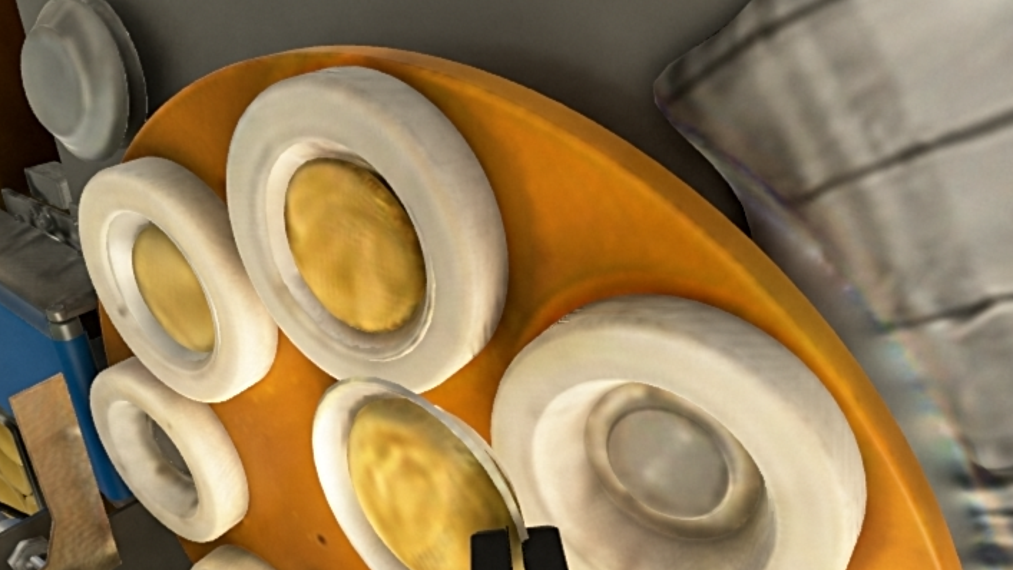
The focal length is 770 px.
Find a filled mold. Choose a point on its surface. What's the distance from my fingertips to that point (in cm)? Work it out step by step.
Where the fingertips would meet: pixel (514, 534), depth ~ 18.1 cm
Filled mold: pixel (131, 249), depth ~ 33.1 cm
Forward = object depth - fingertip depth = 33.1 - 18.1 = 15.0 cm
Right of the fingertips ~ -15.7 cm
Down from the fingertips ~ -9.0 cm
Straight-line distance = sqrt(forward**2 + right**2 + down**2) = sqrt(15.0**2 + (-15.7)**2 + (-9.0)**2) = 23.5 cm
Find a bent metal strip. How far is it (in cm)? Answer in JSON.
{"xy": [62, 443], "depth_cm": 38.7}
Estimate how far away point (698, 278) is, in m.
0.19
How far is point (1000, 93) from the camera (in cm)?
17.8
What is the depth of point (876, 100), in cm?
19.4
